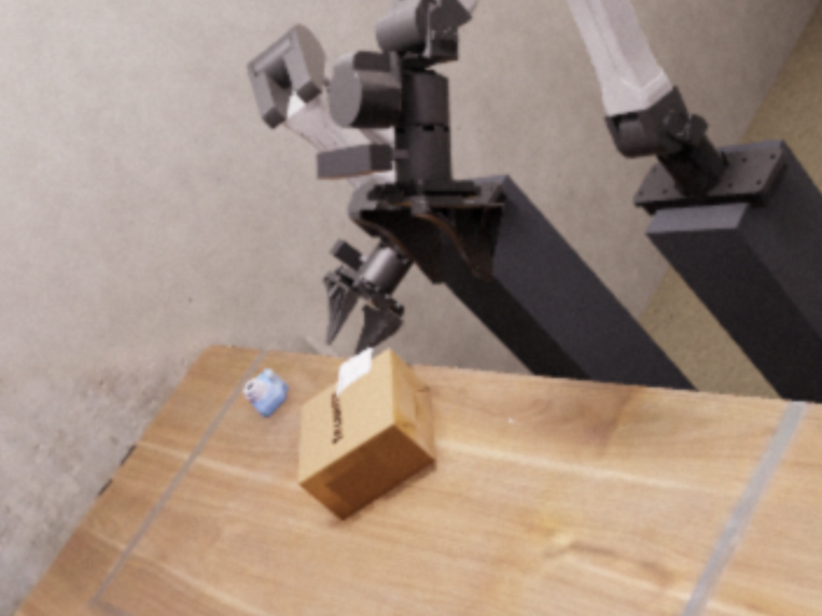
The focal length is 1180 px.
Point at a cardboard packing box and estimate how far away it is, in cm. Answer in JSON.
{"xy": [381, 446], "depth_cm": 142.6}
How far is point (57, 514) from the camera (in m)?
2.014
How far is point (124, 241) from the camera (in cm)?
207.1
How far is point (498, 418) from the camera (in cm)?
142.4
